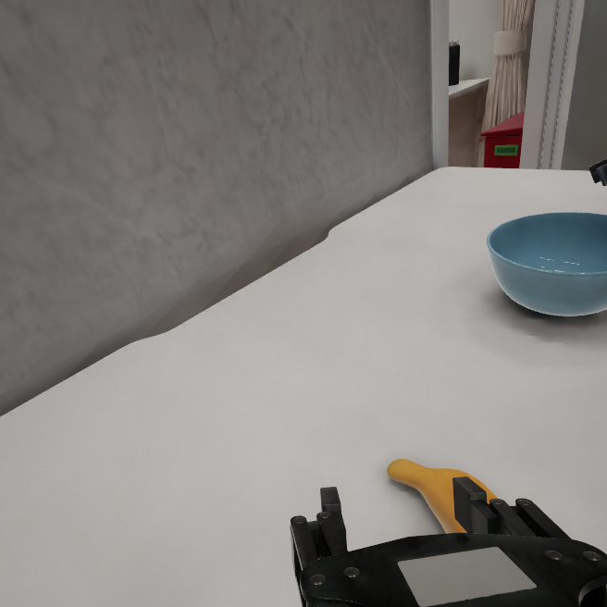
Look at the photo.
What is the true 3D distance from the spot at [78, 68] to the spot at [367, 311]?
40.5 centimeters.

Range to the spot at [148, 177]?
51.3 centimeters.

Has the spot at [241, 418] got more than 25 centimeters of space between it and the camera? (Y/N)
Y.

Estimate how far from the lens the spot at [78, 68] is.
43.8 centimeters.

